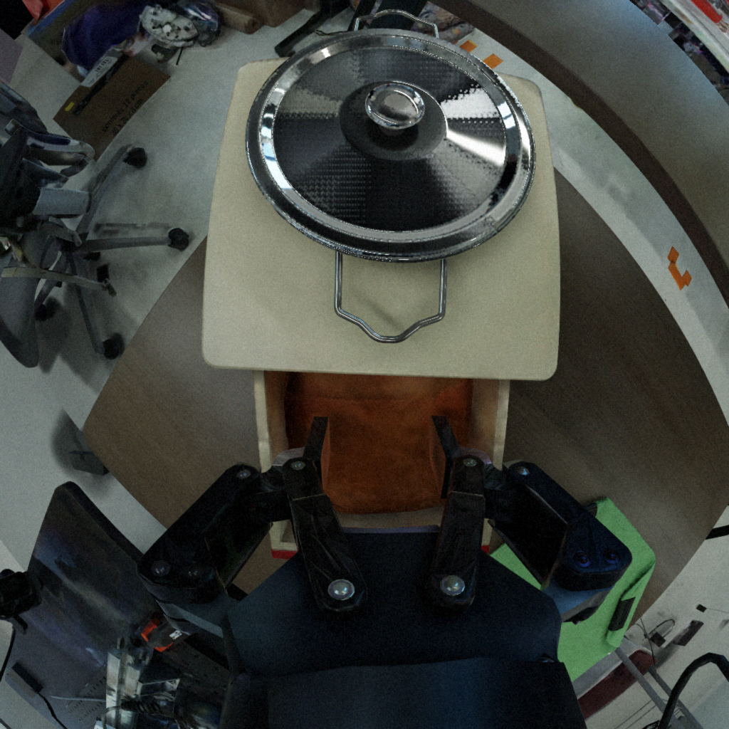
For the round silver cookware near (420, 147) versus the spot at pixel (154, 255), closer to the camera is the round silver cookware near (420, 147).
From the look of it, the silver pot near (339, 265) is 10.8 centimeters from the camera.
In camera coordinates, the spot at pixel (84, 567) has a depth of 25.4 centimeters.
The scene depth at the spot at pixel (273, 386) is 16.2 centimeters.
